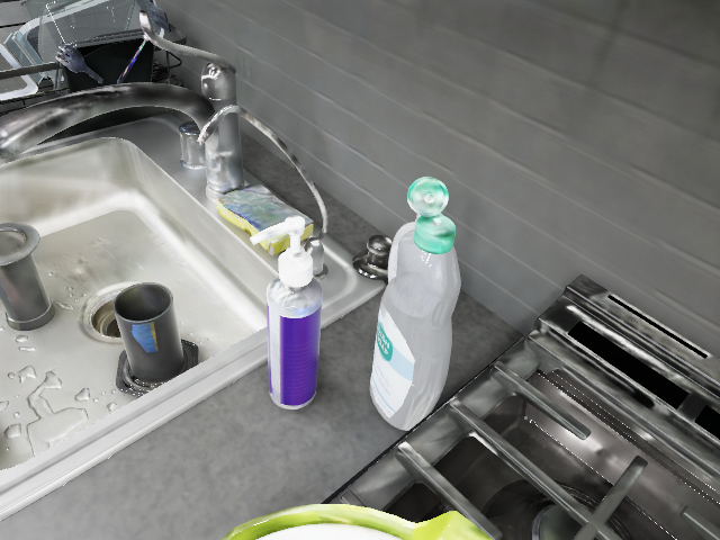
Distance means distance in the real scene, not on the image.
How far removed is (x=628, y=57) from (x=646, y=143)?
7.0 cm

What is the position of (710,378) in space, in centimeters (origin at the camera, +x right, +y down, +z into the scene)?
(28.5, 8.8, 45.6)

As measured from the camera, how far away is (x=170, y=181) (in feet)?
2.713

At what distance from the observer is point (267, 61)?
80.2 centimetres

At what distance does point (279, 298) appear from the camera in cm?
45.5

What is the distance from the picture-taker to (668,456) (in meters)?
0.449

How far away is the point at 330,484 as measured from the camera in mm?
494

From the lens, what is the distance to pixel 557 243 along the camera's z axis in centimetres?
56.4

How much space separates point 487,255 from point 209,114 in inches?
14.83

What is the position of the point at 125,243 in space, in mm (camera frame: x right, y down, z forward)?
(-372, -42, 888)

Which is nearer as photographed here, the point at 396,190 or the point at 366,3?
the point at 366,3

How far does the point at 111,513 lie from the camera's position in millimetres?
457

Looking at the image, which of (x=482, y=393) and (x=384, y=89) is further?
(x=384, y=89)

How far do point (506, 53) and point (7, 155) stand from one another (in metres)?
0.478

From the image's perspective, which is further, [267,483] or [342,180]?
[342,180]

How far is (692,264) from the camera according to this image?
47.3 centimetres

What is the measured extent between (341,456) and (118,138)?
637 millimetres
